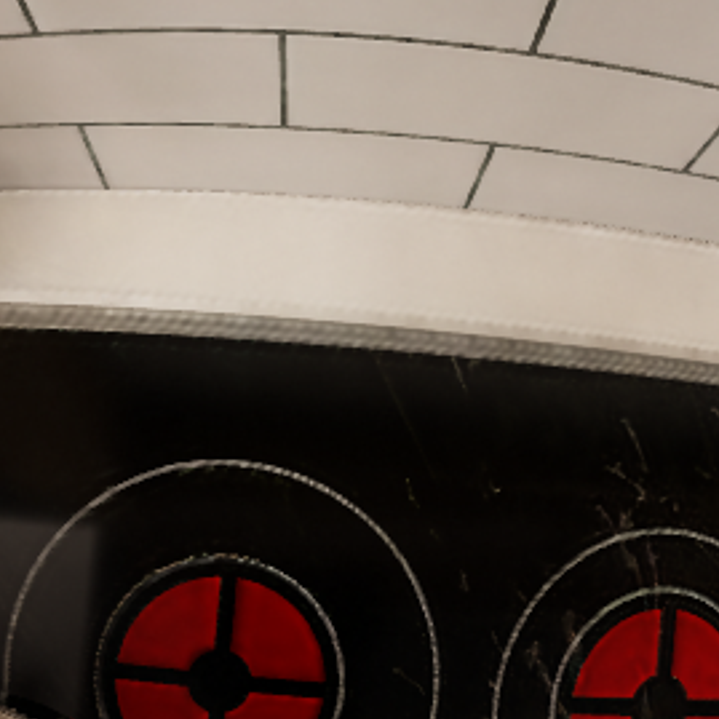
distance camera pixel 86,632
1. 19 centimetres
2. 11 centimetres
Answer:
1
Give me the range from the camera to pixel 330,332.
1. 22 centimetres
2. 11 centimetres
3. 43 centimetres
Answer:
1
Measure the straight-line distance from pixel 388,145 to pixel 330,332.
1. 5 centimetres
2. 3 centimetres
Answer:
1
Need depth of pixel 284,124 from the camera.
1. 5 centimetres
2. 10 centimetres
3. 19 centimetres
Answer:
3
does pixel 388,145 sit further than 28 centimetres away from the lens
1. Yes
2. No
Answer:
2
Checking: how far is pixel 428,511 from my camera right now?
1. 21 centimetres
2. 12 centimetres
Answer:
1
What's the range from the camera to pixel 479,674?
1. 58 centimetres
2. 20 centimetres
3. 34 centimetres
4. 11 centimetres
Answer:
2
